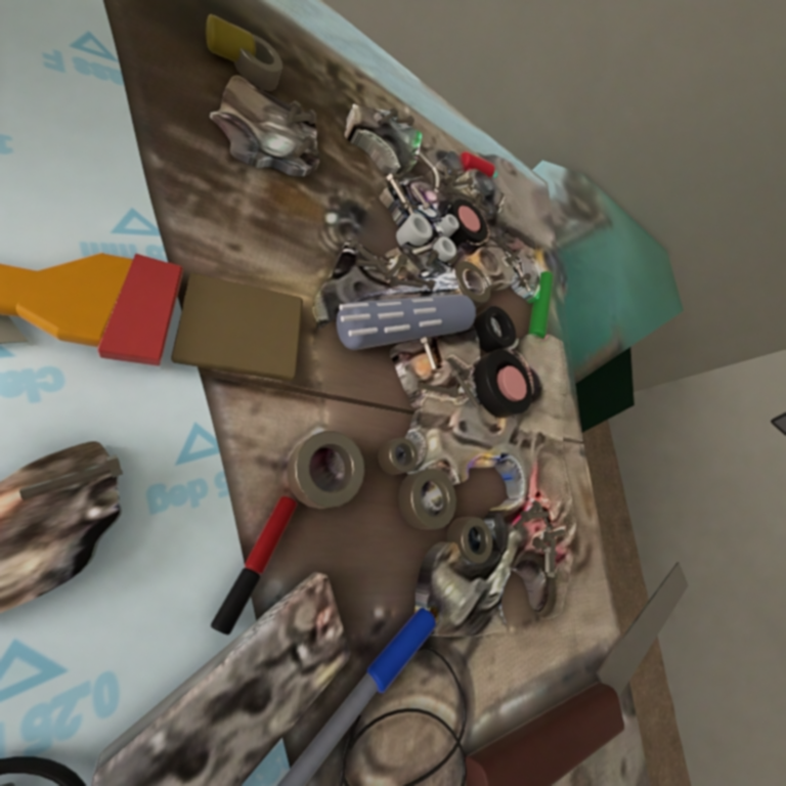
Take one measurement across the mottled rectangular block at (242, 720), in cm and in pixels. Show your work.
Actual span: about 3.9 cm
Endpoints: (199, 669), (269, 752)
Apparent span = sqrt((269 - 199)^2 + (752 - 669)^2) = 109 px
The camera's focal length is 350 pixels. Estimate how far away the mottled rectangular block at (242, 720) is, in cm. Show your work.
Distance = focal length * actual span / apparent span = 350 * 3.9 / 109 = 12.5 cm
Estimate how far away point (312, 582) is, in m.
0.152
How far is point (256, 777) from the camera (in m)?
0.132
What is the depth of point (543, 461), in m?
0.282
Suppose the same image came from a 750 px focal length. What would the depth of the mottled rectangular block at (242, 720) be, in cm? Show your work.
Distance = focal length * actual span / apparent span = 750 * 3.9 / 109 = 26.8 cm
